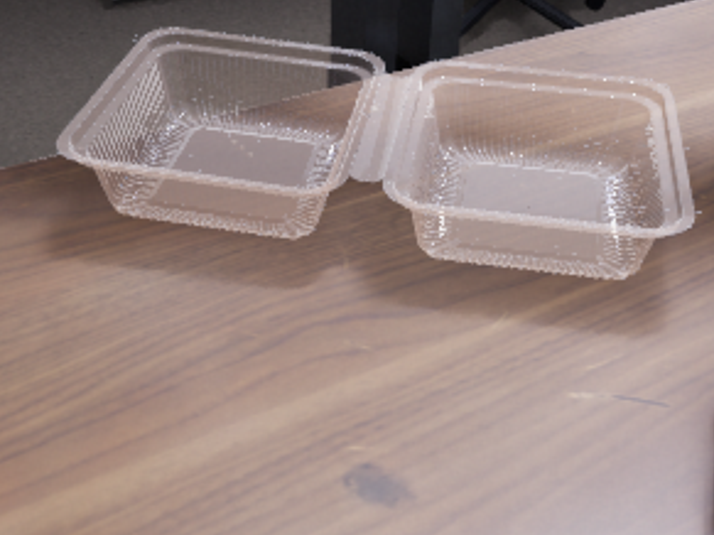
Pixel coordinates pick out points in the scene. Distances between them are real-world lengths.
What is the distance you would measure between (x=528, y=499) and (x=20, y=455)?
182 millimetres

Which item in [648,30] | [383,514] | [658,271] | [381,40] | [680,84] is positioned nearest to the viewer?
[383,514]

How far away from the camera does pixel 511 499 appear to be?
0.33m

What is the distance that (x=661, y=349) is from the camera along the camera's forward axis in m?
0.39

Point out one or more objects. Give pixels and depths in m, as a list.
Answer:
- clear clamshell container (467, 168): 0.486 m

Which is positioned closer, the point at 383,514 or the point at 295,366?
the point at 383,514

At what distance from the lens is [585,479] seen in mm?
336

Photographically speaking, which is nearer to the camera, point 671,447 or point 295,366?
point 671,447

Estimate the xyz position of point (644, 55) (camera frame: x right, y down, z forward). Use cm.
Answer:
(18.8, -13.9, 59.9)

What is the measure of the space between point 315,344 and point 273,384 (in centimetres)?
2.7

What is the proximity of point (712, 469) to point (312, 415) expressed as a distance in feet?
0.49

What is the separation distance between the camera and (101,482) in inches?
13.05

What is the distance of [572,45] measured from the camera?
60.7cm

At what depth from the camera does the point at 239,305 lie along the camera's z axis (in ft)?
1.32

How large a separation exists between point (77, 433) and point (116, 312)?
6.5cm

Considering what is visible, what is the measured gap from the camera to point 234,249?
43.3cm

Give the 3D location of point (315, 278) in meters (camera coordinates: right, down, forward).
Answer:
(-0.019, 0.005, 0.418)

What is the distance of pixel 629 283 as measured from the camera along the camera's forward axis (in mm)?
421
